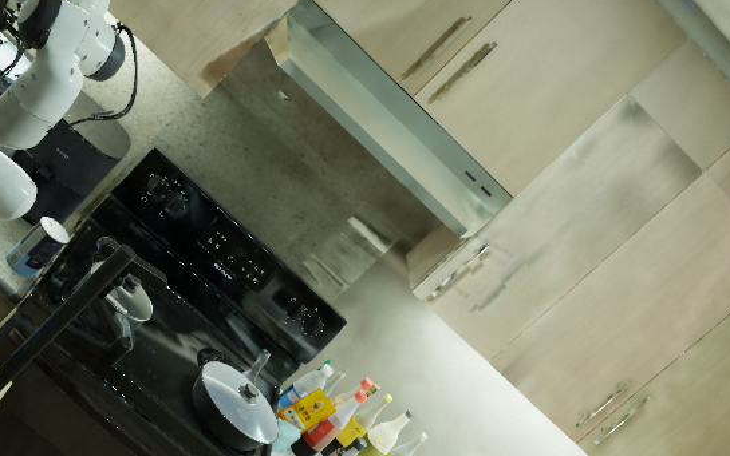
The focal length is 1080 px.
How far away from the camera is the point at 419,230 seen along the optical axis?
3195mm

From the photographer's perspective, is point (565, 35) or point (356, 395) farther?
point (356, 395)

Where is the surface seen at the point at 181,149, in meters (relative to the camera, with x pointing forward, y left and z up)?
(3.109, 0.529, 0.228)

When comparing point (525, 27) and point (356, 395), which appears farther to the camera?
point (356, 395)

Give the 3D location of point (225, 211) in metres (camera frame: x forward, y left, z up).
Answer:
(3.063, 0.396, 0.046)

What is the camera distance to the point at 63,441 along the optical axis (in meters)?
2.615

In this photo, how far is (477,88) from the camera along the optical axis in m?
2.757

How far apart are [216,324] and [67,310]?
43.38 inches

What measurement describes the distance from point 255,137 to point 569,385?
3.738ft

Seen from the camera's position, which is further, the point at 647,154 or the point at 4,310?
the point at 647,154

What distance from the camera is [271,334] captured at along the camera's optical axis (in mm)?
3158

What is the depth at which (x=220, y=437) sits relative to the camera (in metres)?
2.678

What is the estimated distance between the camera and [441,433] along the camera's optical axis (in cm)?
342.0

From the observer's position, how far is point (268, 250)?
3102mm

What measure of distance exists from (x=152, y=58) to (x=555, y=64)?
1.119m

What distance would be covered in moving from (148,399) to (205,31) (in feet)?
3.020

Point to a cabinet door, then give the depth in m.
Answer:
(537, 98), 2.767 m

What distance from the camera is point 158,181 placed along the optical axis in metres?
2.992
